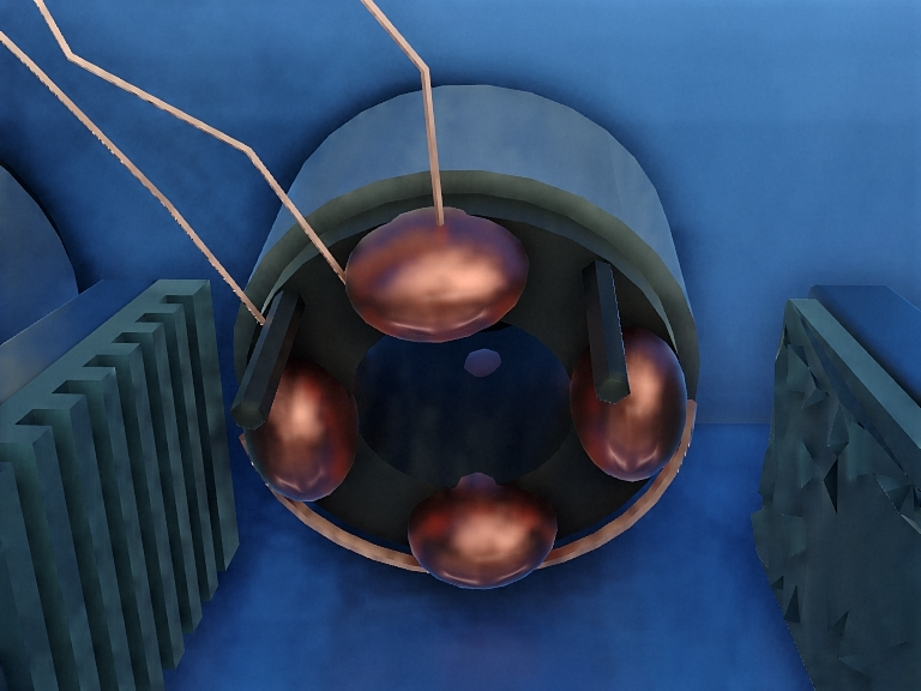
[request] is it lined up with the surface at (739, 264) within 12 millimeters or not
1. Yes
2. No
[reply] 2
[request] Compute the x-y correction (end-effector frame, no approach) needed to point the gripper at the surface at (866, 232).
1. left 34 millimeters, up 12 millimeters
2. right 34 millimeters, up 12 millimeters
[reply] 2
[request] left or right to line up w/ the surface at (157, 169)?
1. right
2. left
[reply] 2
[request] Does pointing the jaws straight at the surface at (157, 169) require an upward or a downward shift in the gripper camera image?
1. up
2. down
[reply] 1
